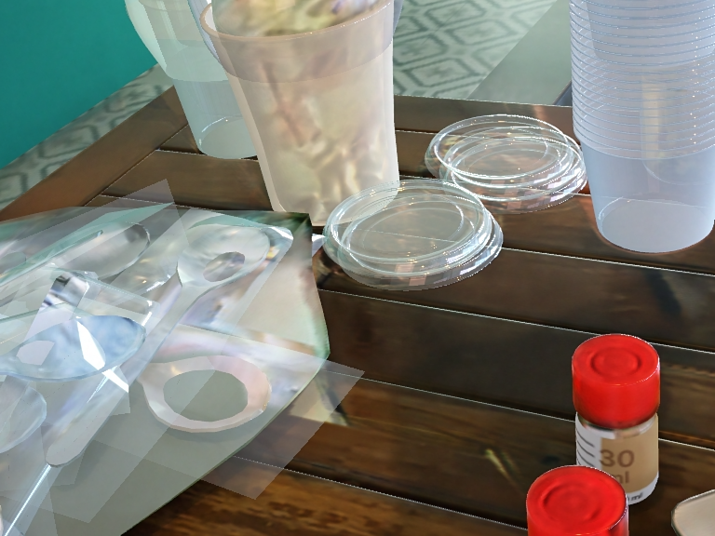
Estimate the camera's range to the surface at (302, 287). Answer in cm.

Approximately 45.3 cm

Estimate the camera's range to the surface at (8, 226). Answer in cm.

Approximately 54.1 cm

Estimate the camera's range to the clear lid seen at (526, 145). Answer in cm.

Approximately 51.7 cm

